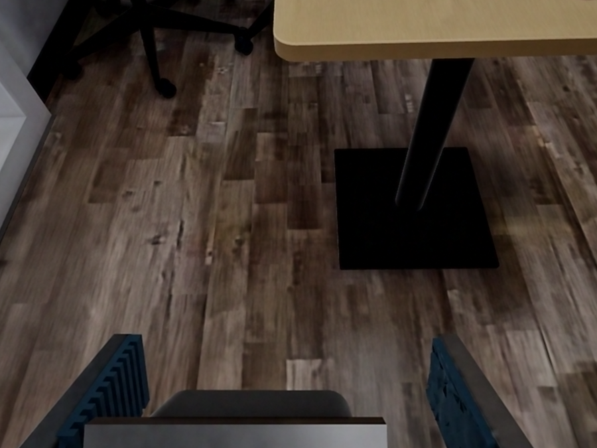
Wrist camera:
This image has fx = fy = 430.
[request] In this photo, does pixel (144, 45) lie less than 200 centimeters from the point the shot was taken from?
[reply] yes
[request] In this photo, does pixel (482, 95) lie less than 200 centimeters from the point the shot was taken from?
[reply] yes
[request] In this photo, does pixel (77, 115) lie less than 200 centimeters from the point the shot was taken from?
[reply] yes
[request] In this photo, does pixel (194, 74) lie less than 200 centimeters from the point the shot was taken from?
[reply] yes
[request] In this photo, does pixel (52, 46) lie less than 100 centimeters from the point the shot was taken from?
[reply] no
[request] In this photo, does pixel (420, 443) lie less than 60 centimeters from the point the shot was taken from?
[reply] no
